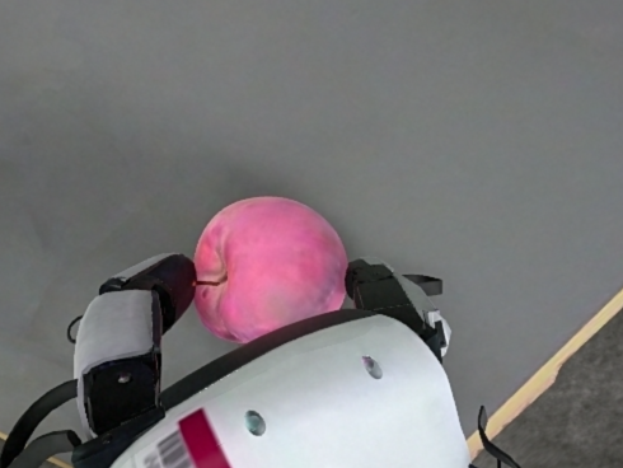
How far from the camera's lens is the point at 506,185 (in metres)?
0.266

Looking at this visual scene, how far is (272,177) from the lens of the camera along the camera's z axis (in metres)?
0.252

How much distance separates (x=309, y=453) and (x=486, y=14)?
238 mm

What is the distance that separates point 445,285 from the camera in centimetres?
28.5

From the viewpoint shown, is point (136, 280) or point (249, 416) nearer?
point (249, 416)

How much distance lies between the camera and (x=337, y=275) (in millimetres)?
192

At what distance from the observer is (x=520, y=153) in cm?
26.0

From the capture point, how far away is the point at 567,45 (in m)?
0.242

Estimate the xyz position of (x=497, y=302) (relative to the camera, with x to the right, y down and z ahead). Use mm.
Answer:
(123, 45, 292)

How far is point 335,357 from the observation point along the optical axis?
0.101 meters

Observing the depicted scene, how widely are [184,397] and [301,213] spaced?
11.0 centimetres

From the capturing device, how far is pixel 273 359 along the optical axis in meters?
0.102

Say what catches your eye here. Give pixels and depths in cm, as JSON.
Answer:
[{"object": "pink peach", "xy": [254, 244], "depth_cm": 17.5}]

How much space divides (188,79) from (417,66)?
0.128 metres

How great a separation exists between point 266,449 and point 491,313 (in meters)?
0.246

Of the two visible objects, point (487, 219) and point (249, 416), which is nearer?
point (249, 416)

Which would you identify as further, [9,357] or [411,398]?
[9,357]

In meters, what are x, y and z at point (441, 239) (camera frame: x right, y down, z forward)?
(0.082, 0.003, 0.274)
